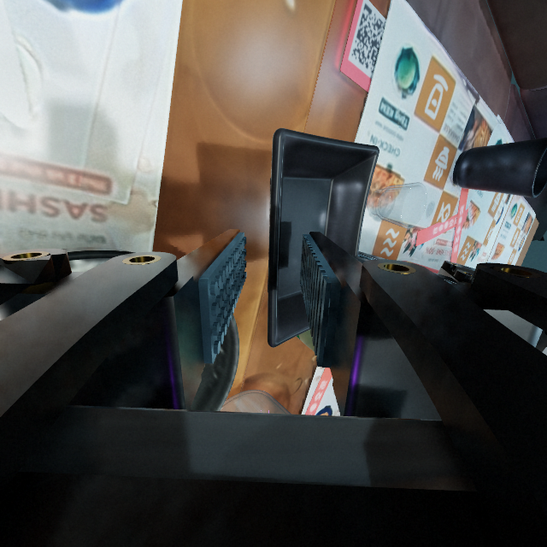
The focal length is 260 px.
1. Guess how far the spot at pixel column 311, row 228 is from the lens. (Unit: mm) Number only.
142
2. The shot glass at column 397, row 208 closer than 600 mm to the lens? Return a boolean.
True
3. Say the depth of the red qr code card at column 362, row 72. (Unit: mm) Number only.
267
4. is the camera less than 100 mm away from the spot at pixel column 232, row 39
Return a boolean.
False
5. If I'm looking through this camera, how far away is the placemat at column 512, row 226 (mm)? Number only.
829
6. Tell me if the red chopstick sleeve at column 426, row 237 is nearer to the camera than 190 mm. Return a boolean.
False
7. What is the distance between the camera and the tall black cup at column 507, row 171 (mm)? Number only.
370
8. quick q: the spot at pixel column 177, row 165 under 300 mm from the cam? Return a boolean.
True
